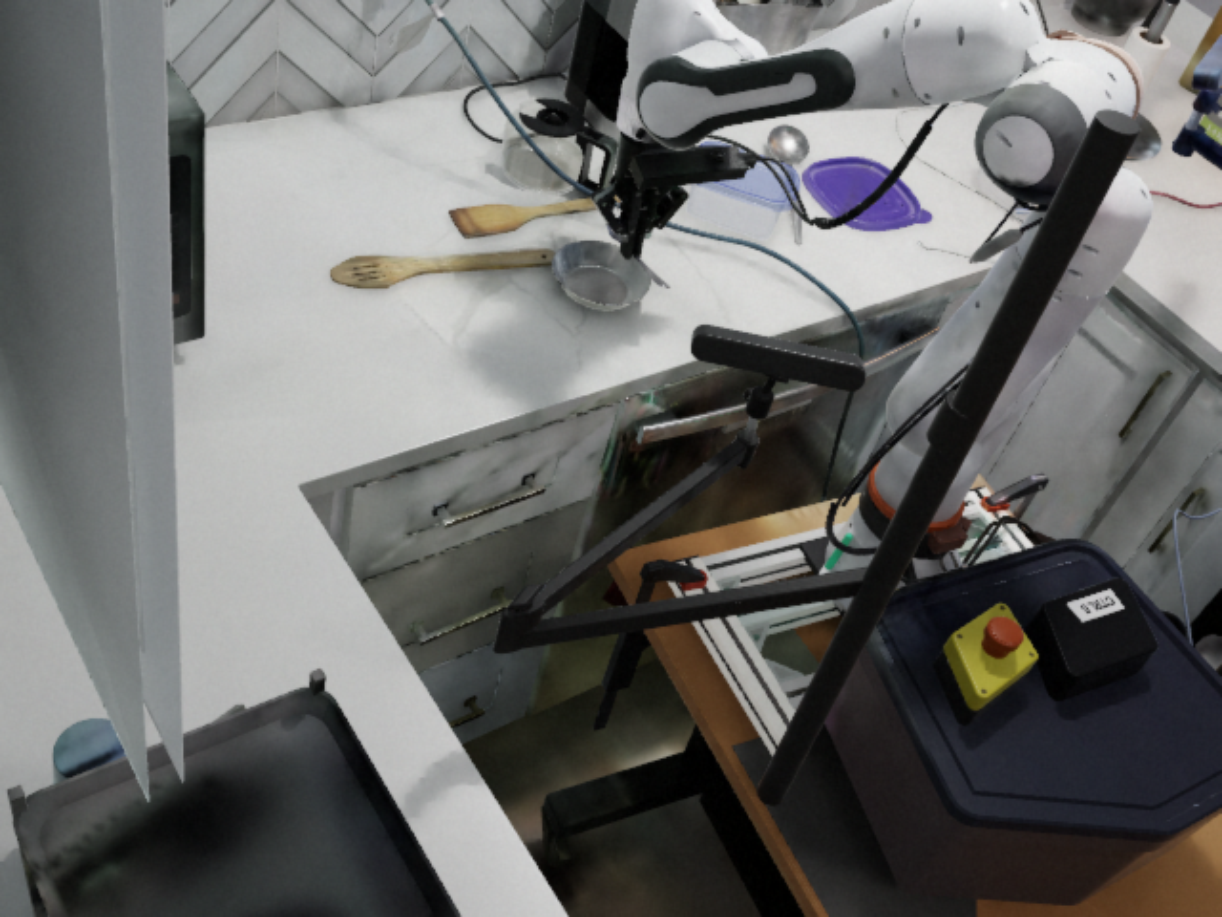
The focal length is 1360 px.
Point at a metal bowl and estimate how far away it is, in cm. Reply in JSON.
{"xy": [629, 281], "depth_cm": 182.1}
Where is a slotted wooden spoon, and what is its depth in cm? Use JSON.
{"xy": [356, 272], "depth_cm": 171.2}
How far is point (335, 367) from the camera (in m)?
1.597
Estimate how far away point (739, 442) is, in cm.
142.0
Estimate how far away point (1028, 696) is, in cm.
145.6
